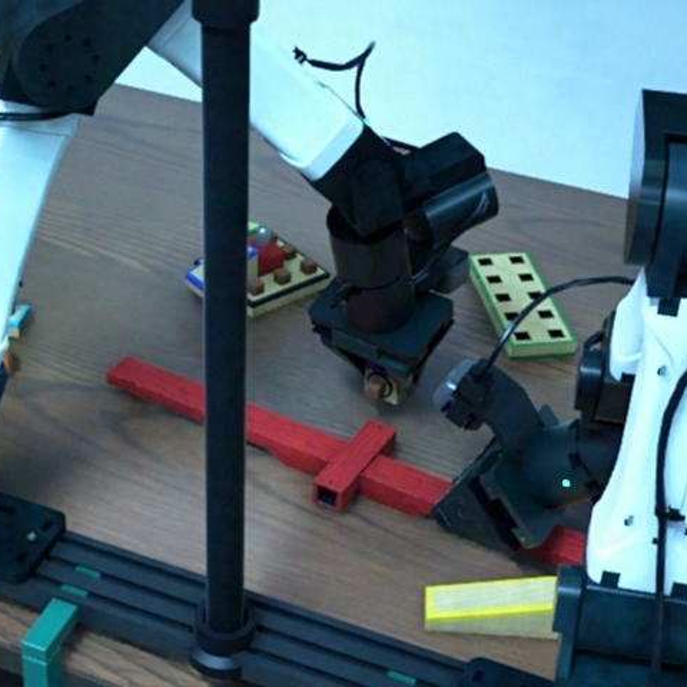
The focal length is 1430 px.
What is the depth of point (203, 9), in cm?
68.5
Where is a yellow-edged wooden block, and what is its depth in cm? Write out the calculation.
Position in the image: (507, 603)
Edge pixels: (491, 581), (491, 634)
Span in pixels = 634 − 581 = 53 px
Physical span ≈ 3.8 cm
Depth = focal length × physical span ÷ span in pixels = 1430 × 3.8 ÷ 53 = 102.5 cm
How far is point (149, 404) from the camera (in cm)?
123.1
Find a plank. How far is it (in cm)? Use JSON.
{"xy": [372, 441], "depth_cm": 115.7}
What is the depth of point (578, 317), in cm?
136.3
